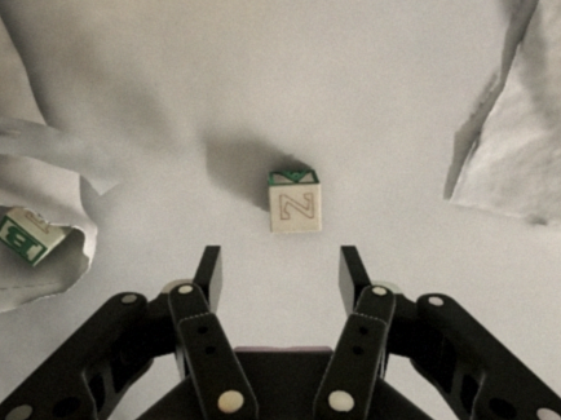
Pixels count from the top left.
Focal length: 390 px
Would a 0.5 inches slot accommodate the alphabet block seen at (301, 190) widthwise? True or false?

False

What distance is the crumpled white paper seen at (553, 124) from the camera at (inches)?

Around 9.5 inches

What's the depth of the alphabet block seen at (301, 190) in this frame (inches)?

Around 8.7 inches

